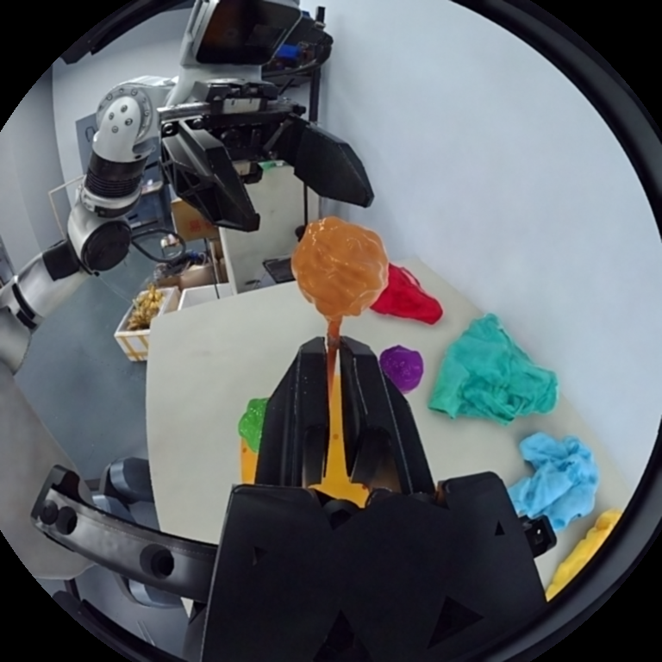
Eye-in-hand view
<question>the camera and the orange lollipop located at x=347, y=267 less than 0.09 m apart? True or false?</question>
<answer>True.</answer>
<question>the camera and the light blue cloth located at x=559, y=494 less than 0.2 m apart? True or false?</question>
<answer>False.</answer>
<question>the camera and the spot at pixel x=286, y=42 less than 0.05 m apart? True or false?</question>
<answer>False.</answer>
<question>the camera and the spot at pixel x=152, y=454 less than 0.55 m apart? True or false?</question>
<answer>True.</answer>
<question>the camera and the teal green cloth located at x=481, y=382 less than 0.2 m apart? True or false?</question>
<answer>False.</answer>
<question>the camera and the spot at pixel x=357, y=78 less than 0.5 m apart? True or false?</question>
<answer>False.</answer>
